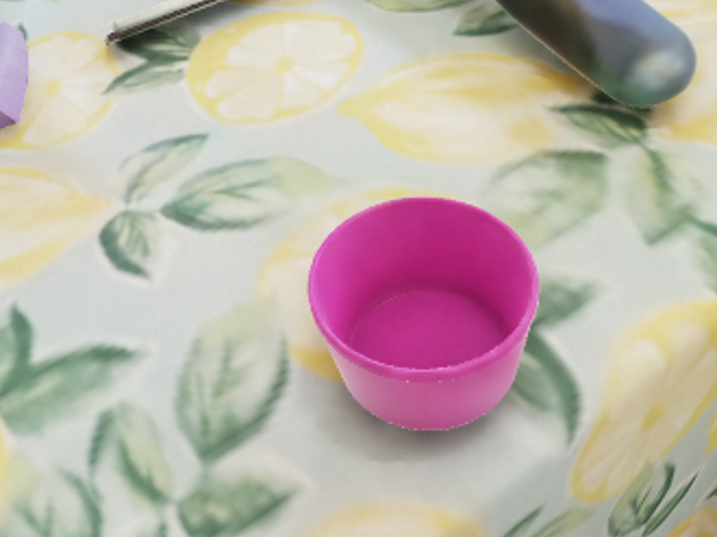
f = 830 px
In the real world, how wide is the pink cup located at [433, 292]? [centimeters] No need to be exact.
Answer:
Roughly 6cm
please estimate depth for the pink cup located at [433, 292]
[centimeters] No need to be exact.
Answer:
Roughly 24cm
